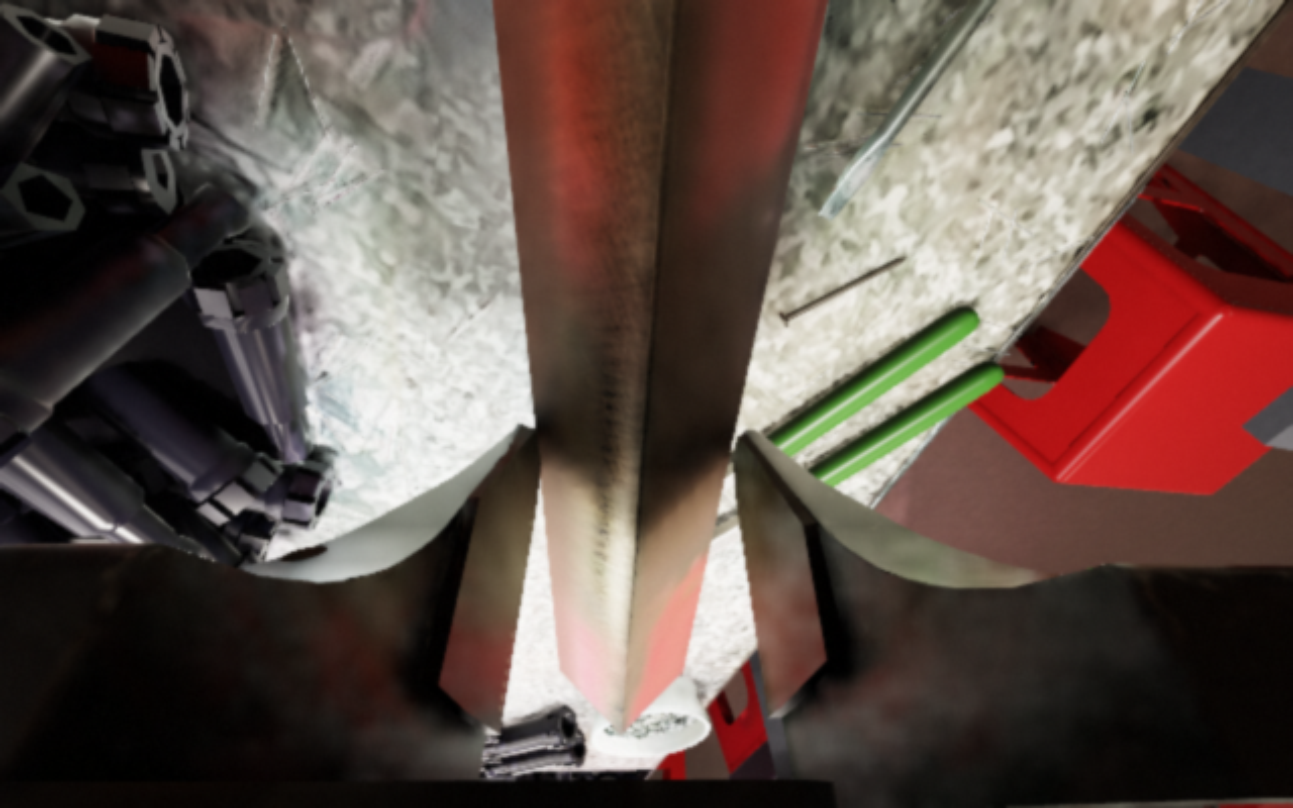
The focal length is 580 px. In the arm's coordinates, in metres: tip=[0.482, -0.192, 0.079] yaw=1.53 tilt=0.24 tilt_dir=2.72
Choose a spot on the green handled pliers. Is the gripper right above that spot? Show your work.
Green handled pliers: at (904, 364)
Where the gripper would land: (620, 308)
Gap right in the picture ~ 0.098 m
Gap up in the picture ~ -0.021 m
Picture right, in the arm's axes = (cos(yaw), sin(yaw)) = (cos(1.53), sin(1.53)) = (0.041, 0.999)
Picture up, in the arm's axes = (-sin(yaw), cos(yaw)) = (-0.999, 0.041)
Move = gap right * picture right + gap up * picture up = 0.098 * (0.041, 0.999) + (-0.021) * (-0.999, 0.041) = (0.025, 0.097) m
Goal = tip + move = (0.482, -0.192) + (0.025, 0.097) = (0.507, -0.095) m
Length of the move = sqrt(0.025**2 + 0.097**2) = 0.100 m
Lined up (within 0.02 m)? 0.100 >= 0.02, so no
